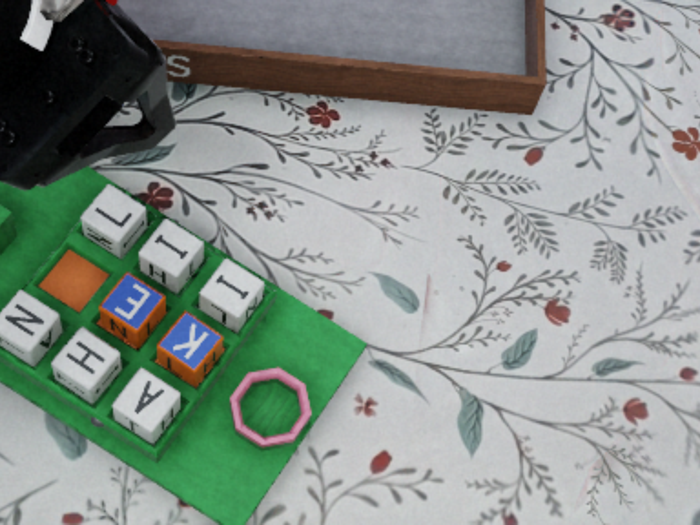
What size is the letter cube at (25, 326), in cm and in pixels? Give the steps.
Physical size ≈ 2.5 cm
Endpoints: (3, 309), (50, 346)
Size in pixels = √((50 − 3)² + (346 − 309)²) = 60 px
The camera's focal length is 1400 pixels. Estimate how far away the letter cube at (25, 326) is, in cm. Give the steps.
Distance = focal length × physical size ÷ size in pixels = 1400 × 2.5 ÷ 60 = 58.3 cm
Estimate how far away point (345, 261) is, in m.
0.635
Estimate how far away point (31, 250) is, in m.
0.604
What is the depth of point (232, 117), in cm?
65.3
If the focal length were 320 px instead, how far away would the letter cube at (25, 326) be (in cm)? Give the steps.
Distance = focal length × physical size ÷ size in pixels = 320 × 2.5 ÷ 60 = 13.3 cm
